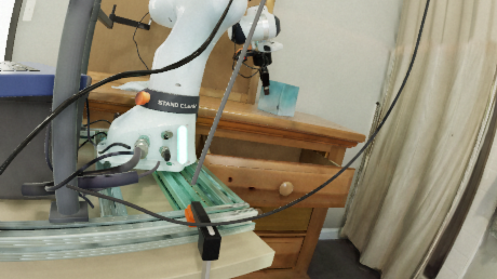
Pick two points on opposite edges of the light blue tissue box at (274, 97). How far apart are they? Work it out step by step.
Real size ≈ 15.0 cm
Endpoints: (260, 94), (295, 102)
Size in the image = √((295 − 260)² + (102 − 94)²) = 36 px
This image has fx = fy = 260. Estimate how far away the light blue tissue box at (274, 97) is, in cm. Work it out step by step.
Distance from the camera = focal length × real size / size in the image = 260 × 15.0 / 36 = 108.3 cm
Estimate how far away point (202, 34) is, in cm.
43.9
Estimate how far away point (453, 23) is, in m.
1.06
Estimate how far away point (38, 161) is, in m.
0.28
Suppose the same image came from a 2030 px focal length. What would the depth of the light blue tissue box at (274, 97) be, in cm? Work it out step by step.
Distance from the camera = focal length × real size / size in the image = 2030 × 15.0 / 36 = 845.8 cm
